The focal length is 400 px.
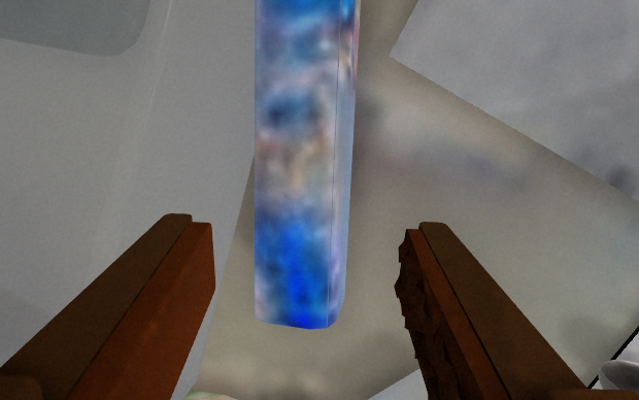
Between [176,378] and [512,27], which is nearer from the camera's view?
[176,378]

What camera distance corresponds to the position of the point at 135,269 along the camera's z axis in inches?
1.86

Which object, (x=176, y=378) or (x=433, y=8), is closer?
(x=176, y=378)

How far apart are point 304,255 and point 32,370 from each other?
5.8 centimetres

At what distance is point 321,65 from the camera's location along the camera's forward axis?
0.078 meters

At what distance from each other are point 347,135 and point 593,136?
2.11 inches

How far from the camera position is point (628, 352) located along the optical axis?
3.89 inches

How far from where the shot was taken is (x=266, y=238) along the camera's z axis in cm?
8.8

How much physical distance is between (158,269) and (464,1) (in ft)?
0.270

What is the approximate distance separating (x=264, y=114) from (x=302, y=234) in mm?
26

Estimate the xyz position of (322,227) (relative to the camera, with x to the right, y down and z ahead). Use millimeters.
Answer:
(1, 6, 86)

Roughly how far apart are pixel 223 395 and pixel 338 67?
0.109m

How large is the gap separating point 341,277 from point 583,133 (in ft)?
0.207

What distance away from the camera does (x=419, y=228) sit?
0.201 feet

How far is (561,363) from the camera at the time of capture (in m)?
0.036

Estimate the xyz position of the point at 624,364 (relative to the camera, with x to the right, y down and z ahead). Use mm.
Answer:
(71, 38, 94)

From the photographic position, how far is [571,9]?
83mm

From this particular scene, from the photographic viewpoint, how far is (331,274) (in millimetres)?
89

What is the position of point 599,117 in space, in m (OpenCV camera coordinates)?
(0.060, -0.018, 0.087)

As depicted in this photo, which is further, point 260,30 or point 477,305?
point 260,30

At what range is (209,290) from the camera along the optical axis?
0.062 m
